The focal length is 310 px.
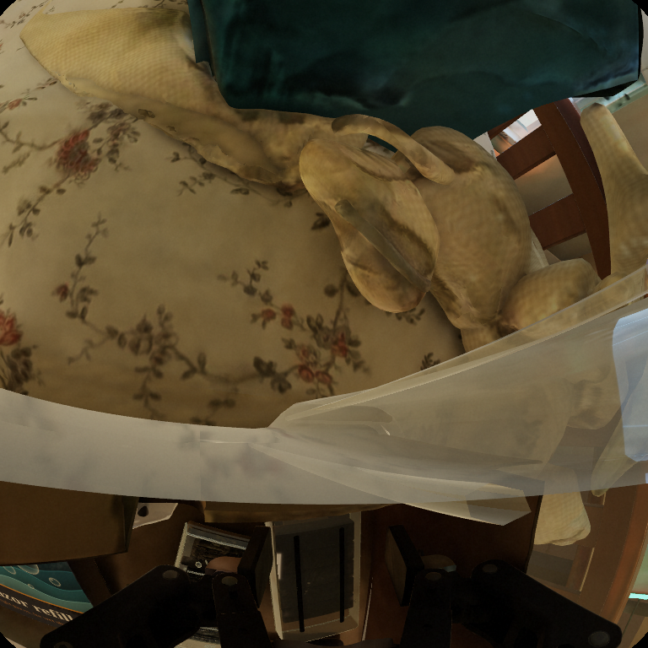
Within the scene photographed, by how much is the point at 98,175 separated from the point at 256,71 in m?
0.111

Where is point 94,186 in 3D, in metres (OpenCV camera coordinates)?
(-0.134, -0.080, 0.133)

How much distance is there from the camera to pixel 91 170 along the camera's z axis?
5.24 inches

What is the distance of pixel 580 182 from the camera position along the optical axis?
0.782 ft

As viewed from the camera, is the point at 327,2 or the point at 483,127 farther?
the point at 483,127

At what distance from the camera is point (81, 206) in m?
0.126

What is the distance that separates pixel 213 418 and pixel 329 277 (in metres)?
0.100

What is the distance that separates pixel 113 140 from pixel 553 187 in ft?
5.146

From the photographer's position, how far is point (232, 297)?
15.0 centimetres

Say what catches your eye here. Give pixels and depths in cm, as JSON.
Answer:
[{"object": "cream blanket", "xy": [440, 192], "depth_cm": 13.1}]

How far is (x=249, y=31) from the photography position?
0.335 feet

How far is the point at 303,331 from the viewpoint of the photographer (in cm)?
16.2

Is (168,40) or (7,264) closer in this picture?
(7,264)

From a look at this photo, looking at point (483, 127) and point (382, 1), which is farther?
point (483, 127)

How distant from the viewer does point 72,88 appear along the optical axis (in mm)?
124

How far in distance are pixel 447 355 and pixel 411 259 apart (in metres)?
0.103

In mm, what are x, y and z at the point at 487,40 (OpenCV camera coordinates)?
(85, -147, 95)

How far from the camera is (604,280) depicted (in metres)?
0.092
